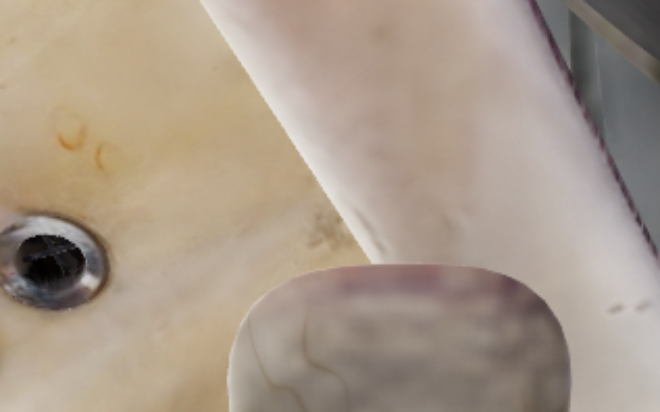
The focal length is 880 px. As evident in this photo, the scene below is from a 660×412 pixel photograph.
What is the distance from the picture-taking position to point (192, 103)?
44.1 centimetres

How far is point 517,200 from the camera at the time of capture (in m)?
0.137

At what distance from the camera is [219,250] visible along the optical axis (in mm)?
488

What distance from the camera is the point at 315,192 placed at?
1.533 ft

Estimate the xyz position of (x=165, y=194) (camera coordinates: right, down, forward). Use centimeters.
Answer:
(-8.7, -0.6, 47.0)

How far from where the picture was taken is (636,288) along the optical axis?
0.148 meters

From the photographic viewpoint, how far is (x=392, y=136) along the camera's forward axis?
0.130 meters

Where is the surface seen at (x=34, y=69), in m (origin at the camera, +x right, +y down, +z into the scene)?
(-0.141, -0.065, 0.425)

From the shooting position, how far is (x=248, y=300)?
0.483 m

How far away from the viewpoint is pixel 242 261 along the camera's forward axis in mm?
488

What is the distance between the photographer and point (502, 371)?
3.74 inches

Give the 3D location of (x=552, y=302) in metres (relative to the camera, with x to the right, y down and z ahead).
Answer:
(0.038, 0.017, 0.149)
